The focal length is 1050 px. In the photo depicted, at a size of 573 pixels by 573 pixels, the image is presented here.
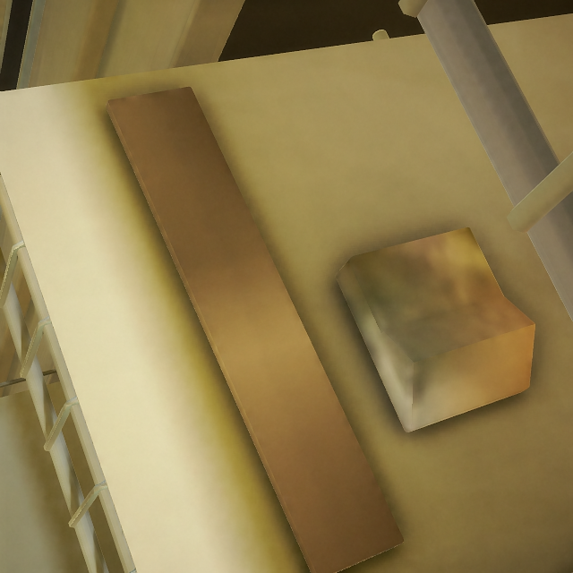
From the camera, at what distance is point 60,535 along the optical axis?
0.560m

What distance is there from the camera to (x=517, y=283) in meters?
0.364

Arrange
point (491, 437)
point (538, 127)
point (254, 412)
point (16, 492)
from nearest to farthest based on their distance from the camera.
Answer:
point (538, 127)
point (254, 412)
point (491, 437)
point (16, 492)

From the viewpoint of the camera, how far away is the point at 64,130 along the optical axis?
32.7 cm

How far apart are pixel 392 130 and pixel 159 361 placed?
0.128 meters

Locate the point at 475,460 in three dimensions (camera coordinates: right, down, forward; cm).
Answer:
(5.9, 5.5, 32.7)

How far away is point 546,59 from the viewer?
0.418 m

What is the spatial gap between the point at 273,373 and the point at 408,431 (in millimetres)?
47

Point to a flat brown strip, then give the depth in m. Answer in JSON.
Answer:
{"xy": [214, 233], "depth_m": 0.325}

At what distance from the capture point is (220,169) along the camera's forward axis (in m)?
0.336

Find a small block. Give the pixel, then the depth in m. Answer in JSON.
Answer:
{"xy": [451, 313], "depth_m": 0.331}

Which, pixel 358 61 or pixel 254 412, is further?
pixel 358 61

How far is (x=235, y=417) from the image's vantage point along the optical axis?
1.003 feet

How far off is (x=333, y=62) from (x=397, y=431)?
0.139 m

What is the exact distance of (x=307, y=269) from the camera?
336mm

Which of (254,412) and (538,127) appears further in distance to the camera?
(254,412)

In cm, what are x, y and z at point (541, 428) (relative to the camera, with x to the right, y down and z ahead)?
(8.3, 4.6, 34.1)

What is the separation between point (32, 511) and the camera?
560mm

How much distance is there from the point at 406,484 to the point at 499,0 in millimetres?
228
